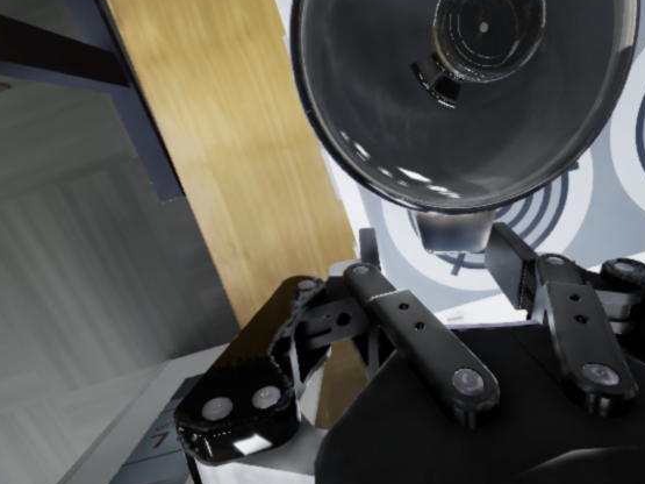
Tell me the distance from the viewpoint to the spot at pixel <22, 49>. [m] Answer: 0.667 m.
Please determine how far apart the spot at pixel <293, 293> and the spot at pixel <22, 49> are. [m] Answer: Around 0.804 m, point to point.
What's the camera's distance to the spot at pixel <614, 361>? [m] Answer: It's 0.068 m away.
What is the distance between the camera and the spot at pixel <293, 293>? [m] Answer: Estimated at 0.111 m.
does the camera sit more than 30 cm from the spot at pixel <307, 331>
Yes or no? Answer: no
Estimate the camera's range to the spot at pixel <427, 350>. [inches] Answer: 3.0 in or so.
